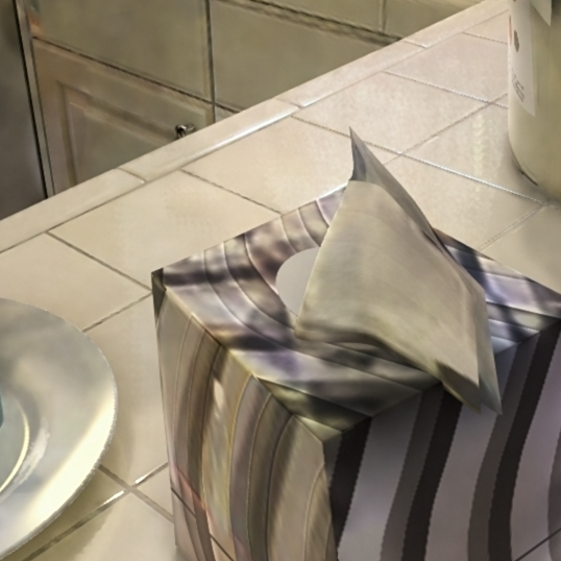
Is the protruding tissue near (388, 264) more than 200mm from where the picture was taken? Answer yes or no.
Yes.
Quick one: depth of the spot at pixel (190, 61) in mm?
1347mm.
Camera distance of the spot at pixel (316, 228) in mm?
384mm.
